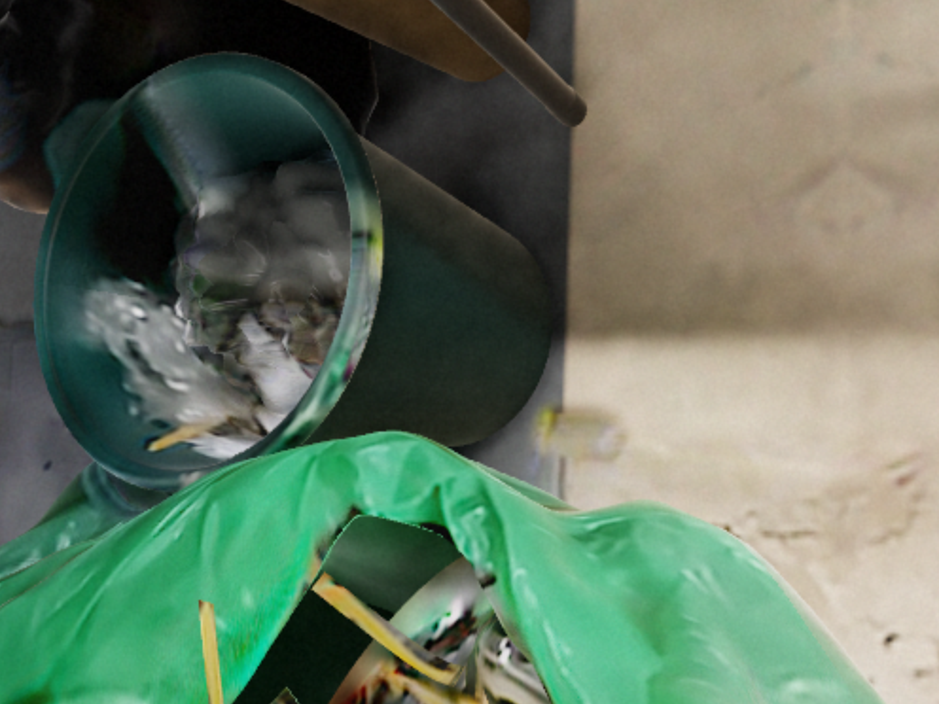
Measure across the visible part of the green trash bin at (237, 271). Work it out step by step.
Real span ≈ 34.6 cm
Edge pixels: (34, 299), (491, 223)
Apparent span = sqrt((491 - 34)^2 + (299 - 223)^2) = 463 px
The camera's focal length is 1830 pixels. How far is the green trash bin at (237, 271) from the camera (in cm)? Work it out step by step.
Depth = focal length * real span / apparent span = 1830 * 34.6 / 463 = 136.8 cm
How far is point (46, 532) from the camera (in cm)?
138.6
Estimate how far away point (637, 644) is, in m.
0.972
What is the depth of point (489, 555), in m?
1.011
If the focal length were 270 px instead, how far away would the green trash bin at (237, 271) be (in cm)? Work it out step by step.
Depth = focal length * real span / apparent span = 270 * 34.6 / 463 = 20.2 cm
